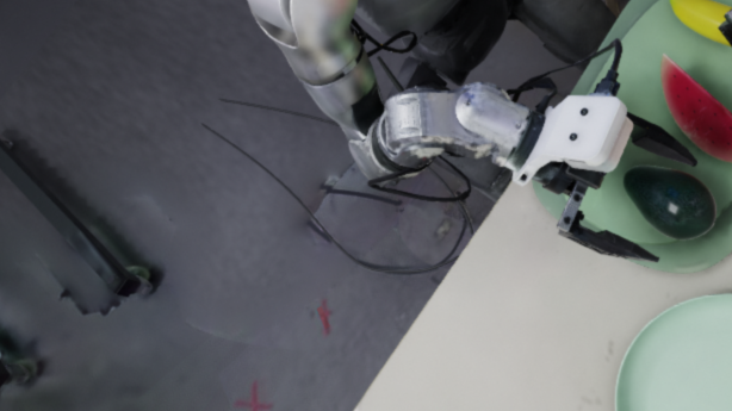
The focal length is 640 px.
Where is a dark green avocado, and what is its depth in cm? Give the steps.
Location: (663, 207)
Endpoints: (638, 165), (705, 232)
Apparent span = sqrt((705 - 638)^2 + (232 - 165)^2) = 95 px
True span: about 8.6 cm
Distance = focal length * true span / apparent span = 640 * 8.6 / 95 = 57.9 cm
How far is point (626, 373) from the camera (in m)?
0.56
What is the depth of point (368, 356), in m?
1.49
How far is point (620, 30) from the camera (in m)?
0.69
